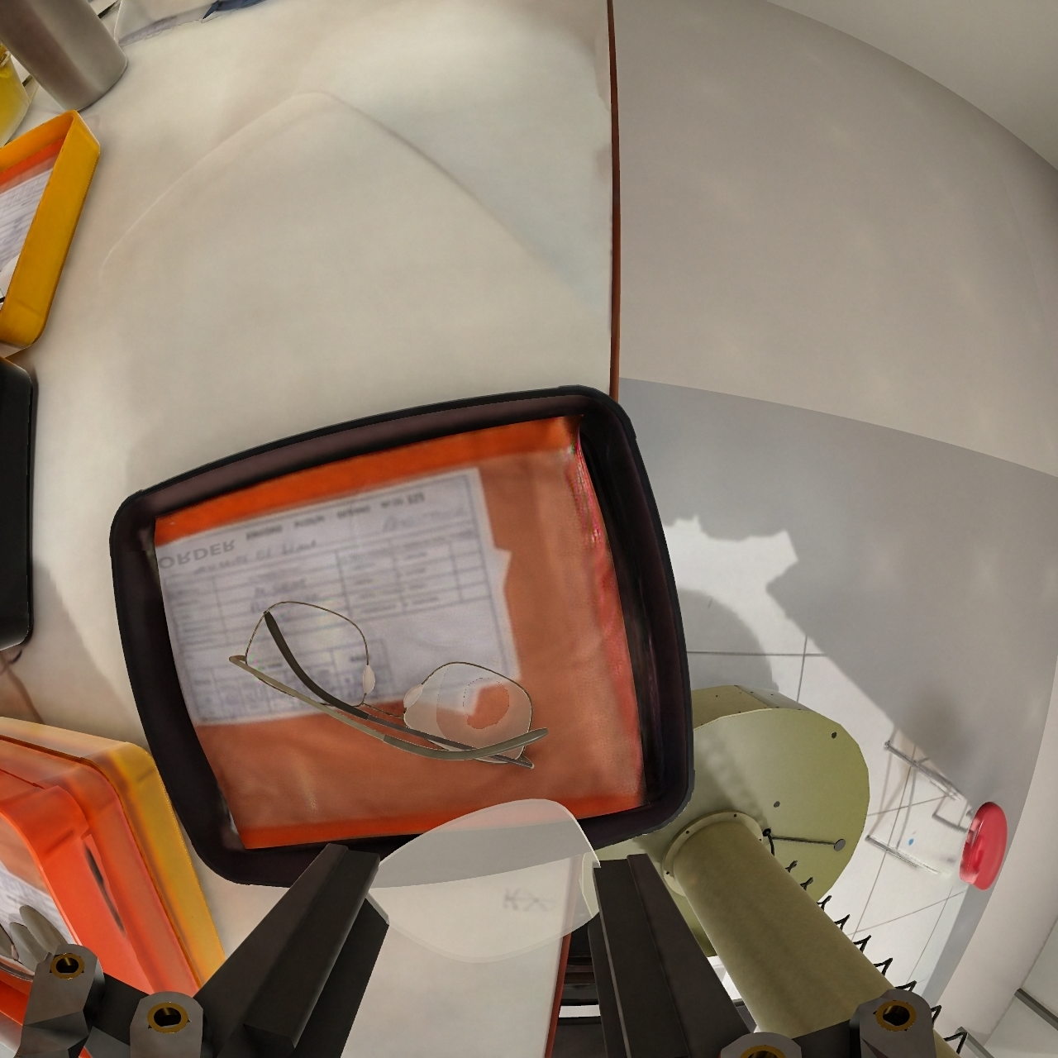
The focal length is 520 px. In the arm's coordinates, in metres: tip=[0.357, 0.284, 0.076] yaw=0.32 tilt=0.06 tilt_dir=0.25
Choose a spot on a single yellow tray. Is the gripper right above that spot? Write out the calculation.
Single yellow tray: pixel (40, 291)
Spot straight below the gripper: (490, 753)
Gap right in the picture ≈ -0.284 m
Gap up in the picture ≈ 0.230 m
Picture right, in the arm's axes = (cos(yaw), sin(yaw)) = (cos(0.32), sin(0.32)) = (0.949, 0.315)
Picture up, in the arm's axes = (-sin(yaw), cos(yaw)) = (-0.315, 0.949)
Move = gap right × picture right + gap up × picture up = -0.284 × (0.949, 0.315) + 0.230 × (-0.315, 0.949) = (-0.342, 0.129) m
Goal = tip + move = (0.357, 0.284) + (-0.342, 0.129) = (0.015, 0.413) m
Length of the move = √((-0.342)² + 0.129²) = 0.366 m
Lined up (within 0.02 m)? 0.366 ≥ 0.02, so no
